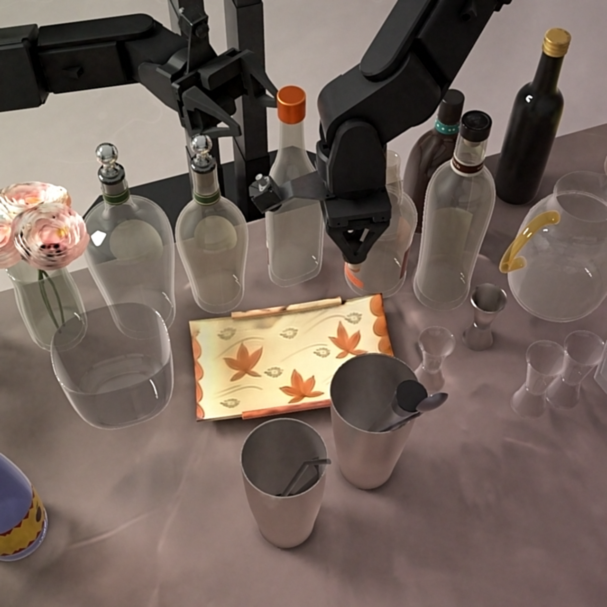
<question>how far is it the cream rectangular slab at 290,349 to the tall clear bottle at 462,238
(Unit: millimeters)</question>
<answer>It comes to 253 mm.</answer>
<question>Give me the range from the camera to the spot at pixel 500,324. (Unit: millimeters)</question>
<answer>Depth: 1185 mm.</answer>
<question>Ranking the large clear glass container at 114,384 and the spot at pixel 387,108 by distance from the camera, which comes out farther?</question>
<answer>My answer is the large clear glass container at 114,384.</answer>
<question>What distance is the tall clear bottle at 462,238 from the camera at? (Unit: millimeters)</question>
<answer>Maybe 1067 mm.</answer>
